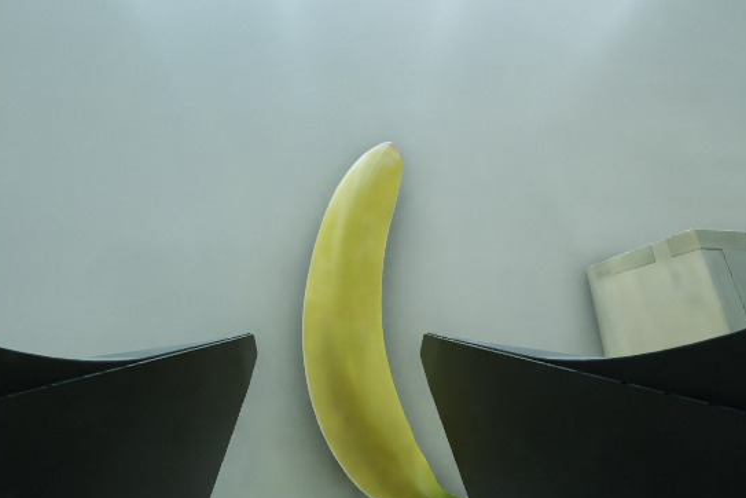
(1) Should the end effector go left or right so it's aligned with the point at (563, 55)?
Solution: Right.
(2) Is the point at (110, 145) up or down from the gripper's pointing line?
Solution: Up.
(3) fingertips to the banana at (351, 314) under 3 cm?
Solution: Yes.
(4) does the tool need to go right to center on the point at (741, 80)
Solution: Yes.
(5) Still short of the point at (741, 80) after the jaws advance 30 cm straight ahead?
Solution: No.
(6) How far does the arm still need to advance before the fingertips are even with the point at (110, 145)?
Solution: 4.9 in.
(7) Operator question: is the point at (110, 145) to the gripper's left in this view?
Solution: Yes.
